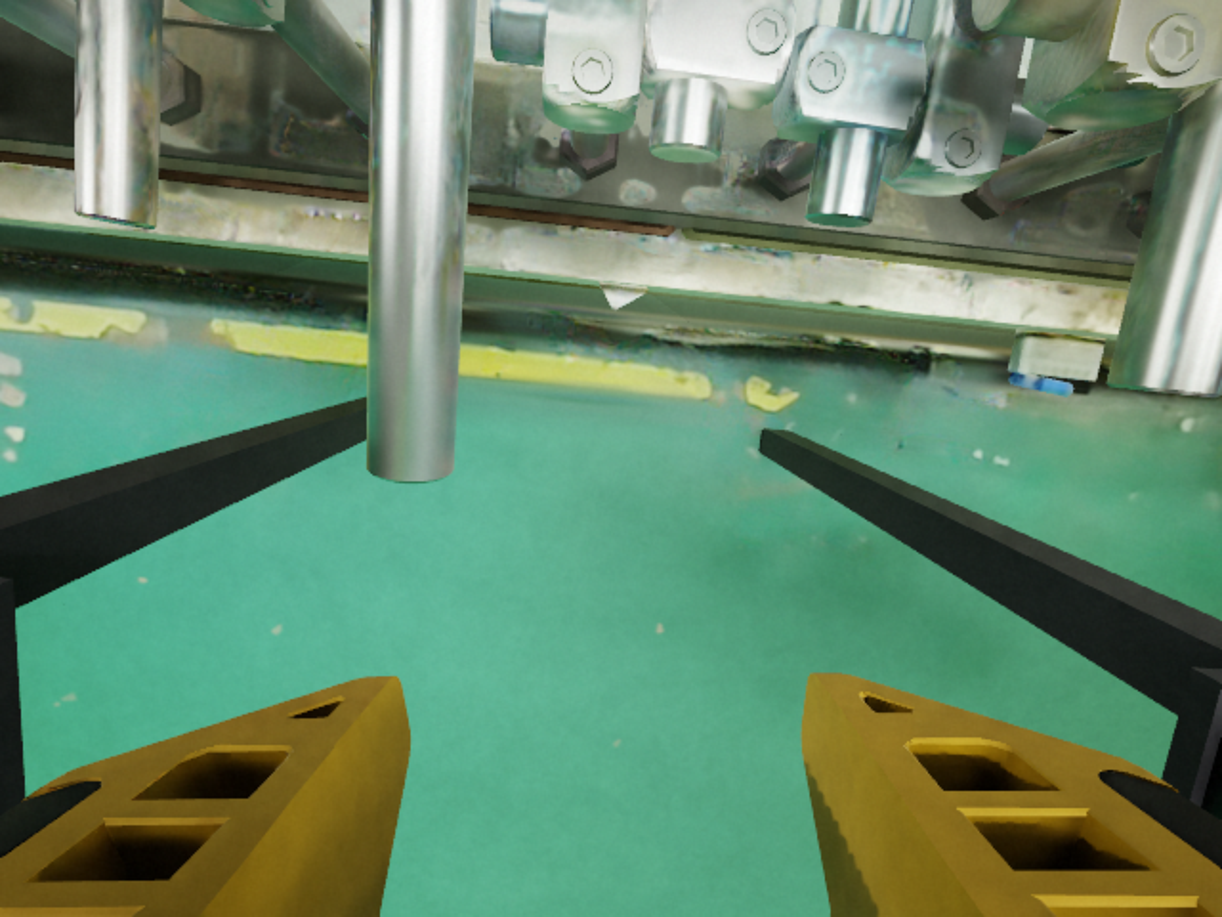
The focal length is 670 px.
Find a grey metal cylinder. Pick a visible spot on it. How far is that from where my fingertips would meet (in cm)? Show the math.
Where the fingertips would meet: pixel (605, 697), depth: about 9.4 cm
Grey metal cylinder: pixel (417, 71), depth: about 15.5 cm
Forward = object depth - fingertip depth = 15.5 - 9.4 = 6.1 cm
Right of the fingertips: about -4.4 cm
Down from the fingertips: about -12.3 cm
Distance = sqrt(forward^2 + right^2 + down^2) = sqrt(6.1^2 + (-4.4)^2 + (-12.3)^2) = 14.4 cm
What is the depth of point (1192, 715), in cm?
24.4
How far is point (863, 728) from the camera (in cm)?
7.3
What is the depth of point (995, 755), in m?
0.070
